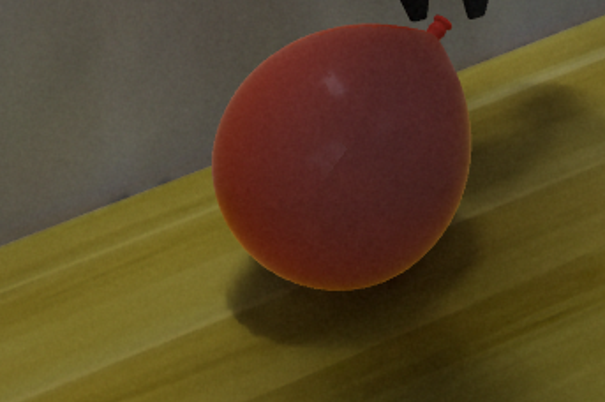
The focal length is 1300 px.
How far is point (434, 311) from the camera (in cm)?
65.2
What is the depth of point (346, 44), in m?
0.655
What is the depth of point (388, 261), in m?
0.647
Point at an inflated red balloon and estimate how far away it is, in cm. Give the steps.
Position in the image: (374, 147)
Endpoints: (213, 184), (470, 133)
Size in the image = √((470 − 213)² + (184 − 133)²) = 262 px
Physical size ≈ 13.3 cm
Depth = focal length × physical size / size in the image = 1300 × 13.3 / 262 = 66.0 cm
